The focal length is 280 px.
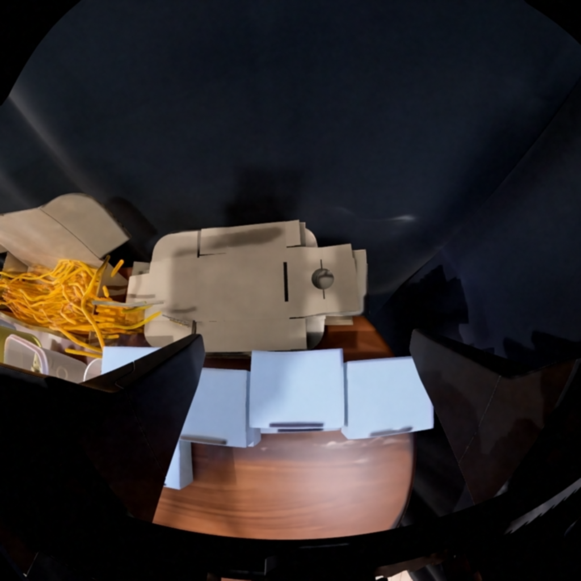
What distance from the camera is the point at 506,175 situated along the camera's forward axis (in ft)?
0.762

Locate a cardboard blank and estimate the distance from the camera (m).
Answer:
(259,320), 0.259 m

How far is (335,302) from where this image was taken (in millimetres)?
257

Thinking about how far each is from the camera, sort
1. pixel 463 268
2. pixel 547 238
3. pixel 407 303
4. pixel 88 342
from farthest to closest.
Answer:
pixel 407 303 → pixel 463 268 → pixel 88 342 → pixel 547 238

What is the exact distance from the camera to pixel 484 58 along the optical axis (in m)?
0.120

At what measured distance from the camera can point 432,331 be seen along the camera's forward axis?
0.491 m

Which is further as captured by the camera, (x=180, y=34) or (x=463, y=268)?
(x=463, y=268)

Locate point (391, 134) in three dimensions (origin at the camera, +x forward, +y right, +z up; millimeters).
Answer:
(210, 91, 140)

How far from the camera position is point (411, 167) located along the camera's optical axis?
0.825 feet

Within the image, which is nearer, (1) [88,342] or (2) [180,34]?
(2) [180,34]

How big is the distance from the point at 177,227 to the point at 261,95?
0.239 metres

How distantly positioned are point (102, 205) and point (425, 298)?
1.823 feet

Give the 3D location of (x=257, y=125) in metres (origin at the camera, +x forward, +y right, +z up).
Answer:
(0.212, -0.029, 0.145)

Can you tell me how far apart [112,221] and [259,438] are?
26.0cm

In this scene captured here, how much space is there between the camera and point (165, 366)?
76 millimetres

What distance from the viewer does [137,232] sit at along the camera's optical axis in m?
0.365

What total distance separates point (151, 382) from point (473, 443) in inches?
3.84

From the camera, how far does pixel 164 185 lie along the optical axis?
27.3 centimetres
